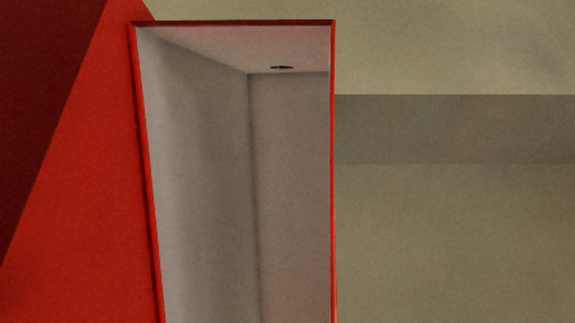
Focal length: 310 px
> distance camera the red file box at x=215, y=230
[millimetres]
300
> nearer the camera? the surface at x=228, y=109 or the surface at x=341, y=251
surface at x=228, y=109
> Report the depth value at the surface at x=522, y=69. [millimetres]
1014
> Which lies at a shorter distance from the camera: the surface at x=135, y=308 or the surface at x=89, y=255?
surface at x=89, y=255
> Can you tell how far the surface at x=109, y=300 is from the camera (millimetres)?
174
